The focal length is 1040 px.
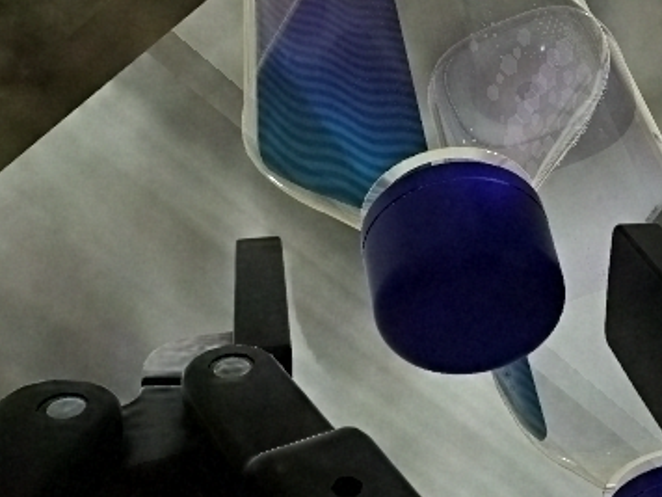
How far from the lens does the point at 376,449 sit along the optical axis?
0.328ft

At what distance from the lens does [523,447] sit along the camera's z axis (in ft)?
1.36

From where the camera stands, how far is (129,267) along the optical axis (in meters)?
0.27

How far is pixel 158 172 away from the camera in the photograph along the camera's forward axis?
12.11 inches

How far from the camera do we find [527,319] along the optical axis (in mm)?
163

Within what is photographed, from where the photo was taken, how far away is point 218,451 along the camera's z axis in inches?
4.35

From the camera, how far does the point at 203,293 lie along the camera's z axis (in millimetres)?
293

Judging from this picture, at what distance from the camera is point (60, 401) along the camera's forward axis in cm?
11.5
